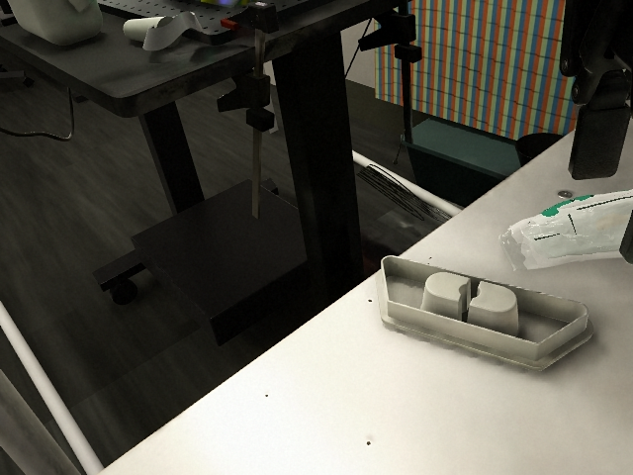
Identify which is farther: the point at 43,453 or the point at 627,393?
the point at 43,453

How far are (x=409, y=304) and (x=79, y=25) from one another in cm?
64.8

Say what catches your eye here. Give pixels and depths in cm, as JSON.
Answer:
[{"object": "white elongated packet", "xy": [576, 237], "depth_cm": 24.2}]

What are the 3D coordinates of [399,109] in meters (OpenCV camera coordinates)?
(0.314, -0.487, 2.075)

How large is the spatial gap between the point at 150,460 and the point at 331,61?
2.206 ft

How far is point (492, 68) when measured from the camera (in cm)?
153.2

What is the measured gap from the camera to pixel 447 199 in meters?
1.752

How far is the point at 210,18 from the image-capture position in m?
0.685

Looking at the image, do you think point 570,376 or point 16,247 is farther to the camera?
point 16,247

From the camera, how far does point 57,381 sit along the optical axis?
4.456 ft

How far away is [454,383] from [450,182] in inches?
60.43

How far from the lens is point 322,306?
1.044 m

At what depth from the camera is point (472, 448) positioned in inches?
7.34

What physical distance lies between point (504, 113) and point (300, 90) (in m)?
0.988

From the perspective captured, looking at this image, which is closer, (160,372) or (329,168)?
(329,168)

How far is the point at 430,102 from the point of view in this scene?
1.750 m

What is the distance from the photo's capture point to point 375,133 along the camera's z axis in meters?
2.183

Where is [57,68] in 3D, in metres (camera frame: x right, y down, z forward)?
(-0.310, -0.202, 0.653)
